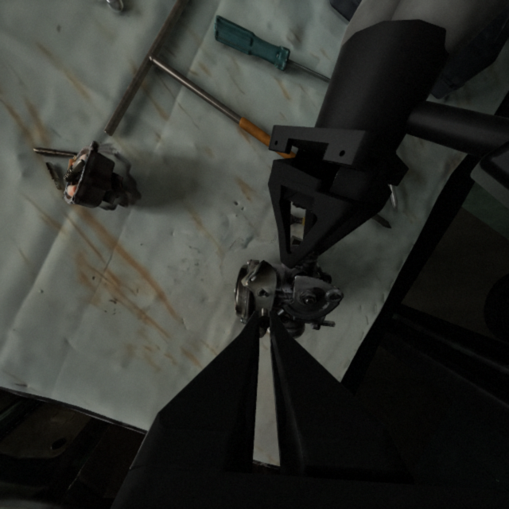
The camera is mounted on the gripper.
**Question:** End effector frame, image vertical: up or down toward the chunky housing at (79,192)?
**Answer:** Up.

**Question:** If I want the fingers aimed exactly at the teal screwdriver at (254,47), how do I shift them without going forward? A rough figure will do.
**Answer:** 1 cm to the left, then 24 cm up.

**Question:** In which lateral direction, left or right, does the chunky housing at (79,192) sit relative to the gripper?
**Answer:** Left.

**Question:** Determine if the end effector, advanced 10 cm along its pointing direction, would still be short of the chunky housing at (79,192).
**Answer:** No.

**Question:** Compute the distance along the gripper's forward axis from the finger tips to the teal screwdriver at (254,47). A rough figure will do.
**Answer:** 16 cm.

